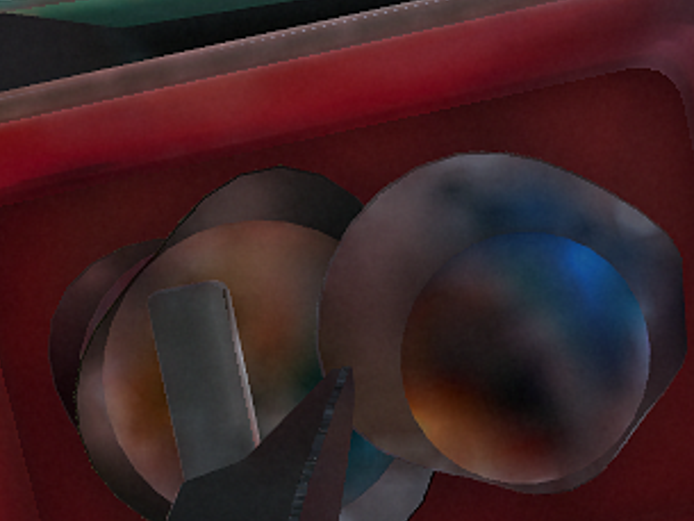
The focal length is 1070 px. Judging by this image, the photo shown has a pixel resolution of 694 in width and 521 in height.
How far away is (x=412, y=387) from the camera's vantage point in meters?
0.185

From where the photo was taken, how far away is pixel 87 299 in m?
0.201

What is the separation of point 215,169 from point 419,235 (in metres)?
0.040

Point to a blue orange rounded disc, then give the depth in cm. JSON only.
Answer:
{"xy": [542, 287], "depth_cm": 18.4}

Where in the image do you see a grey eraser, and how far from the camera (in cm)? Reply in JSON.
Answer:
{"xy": [194, 390], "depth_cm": 17.9}

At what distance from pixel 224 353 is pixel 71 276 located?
0.040 m

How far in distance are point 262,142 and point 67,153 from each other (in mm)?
35

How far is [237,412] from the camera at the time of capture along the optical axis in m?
0.179

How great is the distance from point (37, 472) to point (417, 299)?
0.078 m

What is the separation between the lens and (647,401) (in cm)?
18.7

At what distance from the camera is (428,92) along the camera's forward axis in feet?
0.602

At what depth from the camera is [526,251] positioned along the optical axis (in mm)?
185

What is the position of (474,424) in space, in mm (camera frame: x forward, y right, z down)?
(184, 22, 29)

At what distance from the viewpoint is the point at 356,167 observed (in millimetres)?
195

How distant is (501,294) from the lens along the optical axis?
0.184 meters

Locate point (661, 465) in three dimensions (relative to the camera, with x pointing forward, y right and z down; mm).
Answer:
(188, 57, 38)
